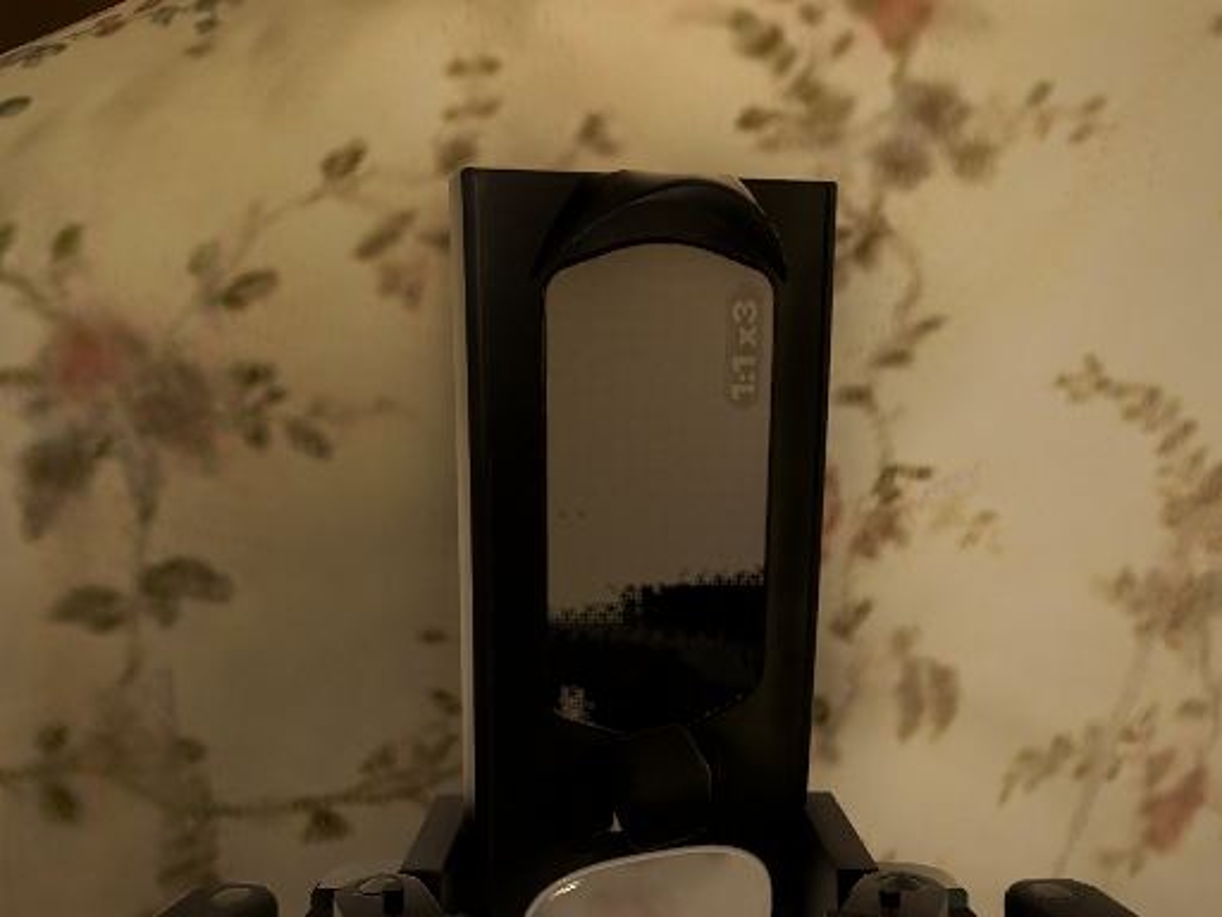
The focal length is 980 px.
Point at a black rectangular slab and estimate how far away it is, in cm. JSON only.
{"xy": [626, 290], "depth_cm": 14.3}
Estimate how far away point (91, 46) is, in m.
0.213
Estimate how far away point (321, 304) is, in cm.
19.0
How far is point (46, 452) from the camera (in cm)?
18.5
